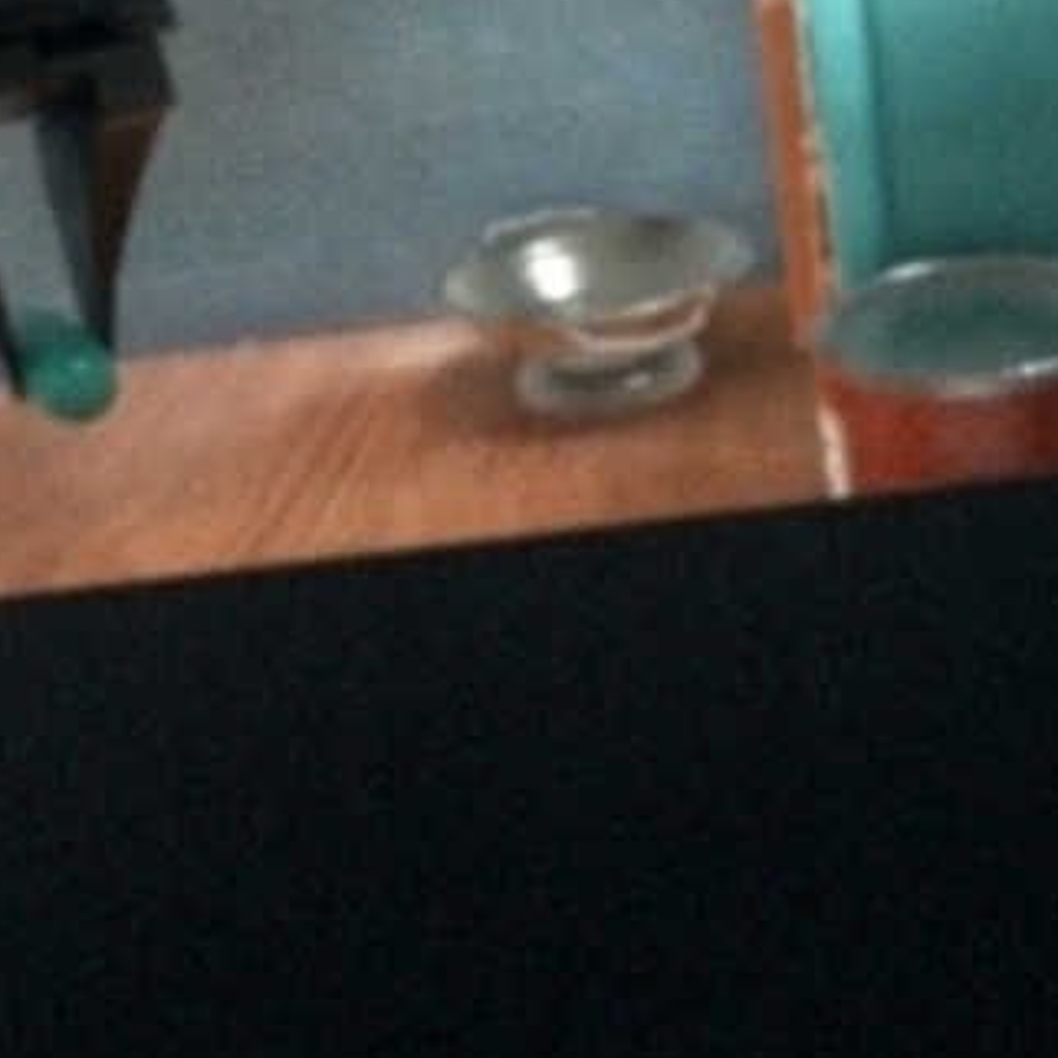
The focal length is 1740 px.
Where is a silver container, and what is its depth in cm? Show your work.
Pixel: (514, 300)
Edges: (446, 313), (706, 313)
Apparent size = 706 - 446 = 260 px
Physical size ≈ 8.4 cm
Distance = focal length · physical size / apparent size = 1740 · 8.4 / 260 = 56.2 cm
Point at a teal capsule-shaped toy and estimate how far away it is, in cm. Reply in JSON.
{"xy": [73, 369], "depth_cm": 50.1}
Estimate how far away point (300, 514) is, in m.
0.53
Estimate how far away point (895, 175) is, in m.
0.39
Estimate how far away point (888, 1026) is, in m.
0.15
